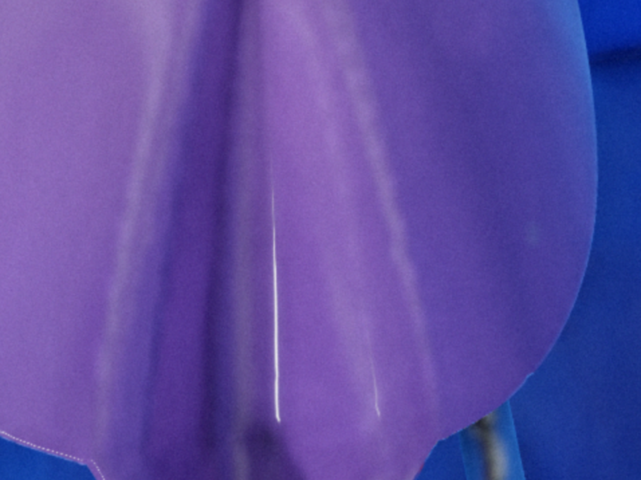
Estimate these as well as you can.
> How much distance separates the camera from pixel <91, 467>? No need to be exact. Say it as you would aloud.
Three inches
> camera to pixel <234, 326> distance pls
No need to be exact. Say it as you would aloud.
Three inches
> Estimate how far from the lens pixel <633, 250> is. No need to be exact. Say it as you would aloud.
Six inches
> For this image, determine the depth of pixel <566, 235>. No need to be exact. Say it as you would aloud.
Four inches
> What's the depth to pixel <574, 447>? No need to be exact. Say it as you would aloud.
Five inches
> At what distance from the camera does pixel <569, 366> appear? No need to be exact. Say it as you would aloud.
Six inches
> Tell me the distance from the viewpoint to pixel <0, 243>. No need to be exact. Say it as you would aloud.
Three inches
> How far off is pixel <574, 447> from pixel <0, 243>? No need to be exact. Say it as you would aloud.
Four inches
